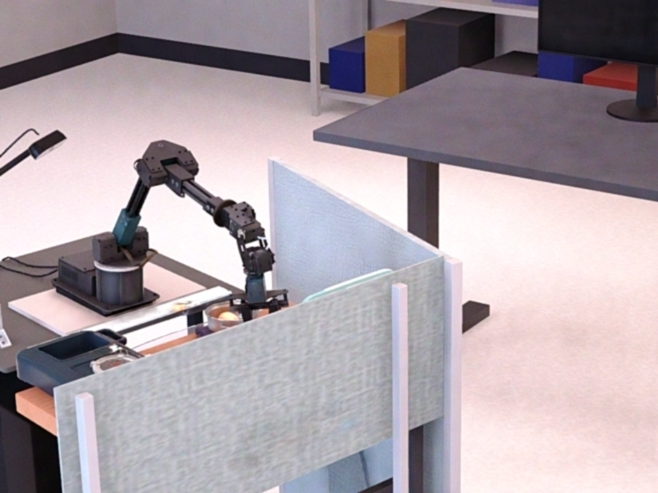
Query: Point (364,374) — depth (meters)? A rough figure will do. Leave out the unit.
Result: 2.7
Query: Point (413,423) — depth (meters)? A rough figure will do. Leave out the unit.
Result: 2.8
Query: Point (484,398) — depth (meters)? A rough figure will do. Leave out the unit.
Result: 4.3
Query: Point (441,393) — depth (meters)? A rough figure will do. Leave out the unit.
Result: 2.8
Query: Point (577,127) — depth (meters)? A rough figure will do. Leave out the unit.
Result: 4.1
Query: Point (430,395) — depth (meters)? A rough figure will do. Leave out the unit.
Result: 2.8
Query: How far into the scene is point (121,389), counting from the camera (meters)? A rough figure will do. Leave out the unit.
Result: 2.4
